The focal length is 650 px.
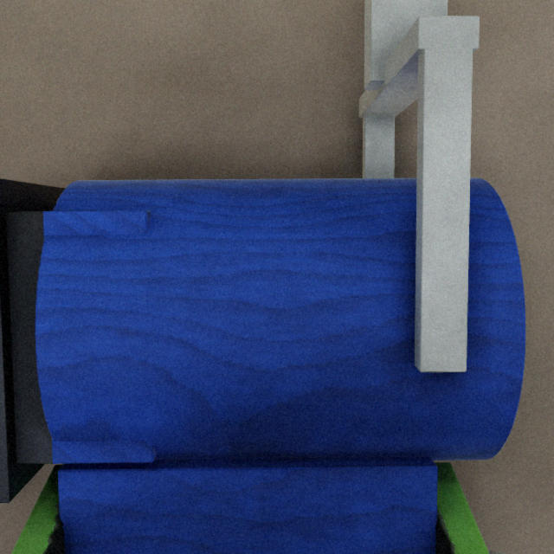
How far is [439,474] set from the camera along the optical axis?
0.470 feet

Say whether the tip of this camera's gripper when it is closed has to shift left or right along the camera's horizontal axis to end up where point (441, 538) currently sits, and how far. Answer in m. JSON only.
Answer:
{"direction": "right", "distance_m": 0.037}

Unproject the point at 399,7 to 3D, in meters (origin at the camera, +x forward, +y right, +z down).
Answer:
(0.135, 0.025, -0.056)

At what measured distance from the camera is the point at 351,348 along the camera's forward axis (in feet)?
0.377

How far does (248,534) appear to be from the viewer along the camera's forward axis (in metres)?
0.127

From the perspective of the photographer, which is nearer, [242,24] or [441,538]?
[441,538]

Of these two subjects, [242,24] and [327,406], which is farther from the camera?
[242,24]

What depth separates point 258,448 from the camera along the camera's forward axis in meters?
0.126

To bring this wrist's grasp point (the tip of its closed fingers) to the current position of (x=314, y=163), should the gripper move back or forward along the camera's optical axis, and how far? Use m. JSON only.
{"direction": "forward", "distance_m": 0.030}

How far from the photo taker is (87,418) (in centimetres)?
11.9

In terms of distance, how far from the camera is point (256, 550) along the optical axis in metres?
0.128

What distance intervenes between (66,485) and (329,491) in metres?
0.051

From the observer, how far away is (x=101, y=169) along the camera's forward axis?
18.6 cm

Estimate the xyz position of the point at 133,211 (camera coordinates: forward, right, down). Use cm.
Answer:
(12.0, -2.6, -1.2)

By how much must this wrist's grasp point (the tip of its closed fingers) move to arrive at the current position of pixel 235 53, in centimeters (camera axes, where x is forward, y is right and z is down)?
(2.7, -0.6, -11.1)

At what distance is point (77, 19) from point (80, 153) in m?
0.037

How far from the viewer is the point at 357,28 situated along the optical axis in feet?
0.601

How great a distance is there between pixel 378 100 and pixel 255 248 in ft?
0.184

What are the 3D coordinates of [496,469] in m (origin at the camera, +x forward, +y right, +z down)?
(0.196, 0.066, 0.058)

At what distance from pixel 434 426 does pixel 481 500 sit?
9.1 cm

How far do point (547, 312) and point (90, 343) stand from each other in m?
0.136

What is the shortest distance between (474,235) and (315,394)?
42mm

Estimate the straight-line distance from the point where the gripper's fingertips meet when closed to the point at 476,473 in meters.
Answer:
0.077

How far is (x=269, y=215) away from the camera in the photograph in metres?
0.123

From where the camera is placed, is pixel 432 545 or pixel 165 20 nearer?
pixel 432 545
